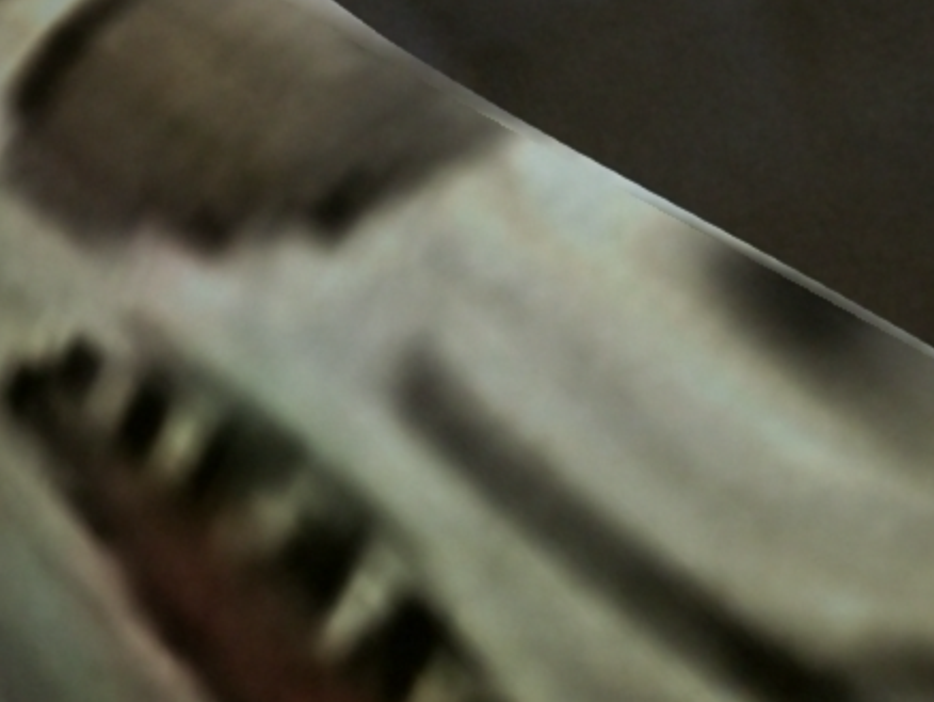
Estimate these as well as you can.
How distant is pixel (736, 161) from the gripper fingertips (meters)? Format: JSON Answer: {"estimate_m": 0.303}
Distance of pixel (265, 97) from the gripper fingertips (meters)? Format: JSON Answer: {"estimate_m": 0.061}
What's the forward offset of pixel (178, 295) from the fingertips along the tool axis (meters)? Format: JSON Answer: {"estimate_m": 0.017}
